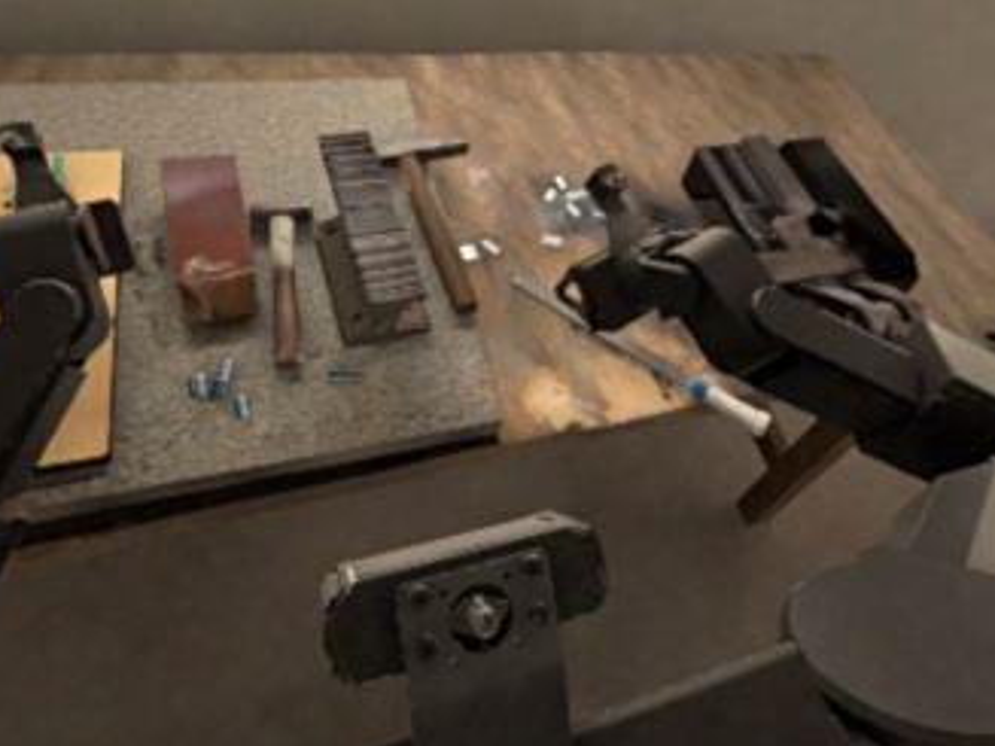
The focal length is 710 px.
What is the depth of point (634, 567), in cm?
169.7
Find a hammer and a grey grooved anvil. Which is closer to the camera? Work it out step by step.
Hammer: pixel (403, 150), depth ≈ 95.9 cm
Grey grooved anvil: pixel (387, 272), depth ≈ 71.2 cm
Compare the depths: 71.2 < 95.9
Answer: grey grooved anvil
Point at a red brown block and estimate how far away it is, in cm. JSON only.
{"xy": [217, 260], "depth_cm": 73.8}
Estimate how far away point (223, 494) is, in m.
0.68
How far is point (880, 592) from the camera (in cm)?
34.7
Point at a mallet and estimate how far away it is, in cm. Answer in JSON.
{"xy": [284, 321], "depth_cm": 76.0}
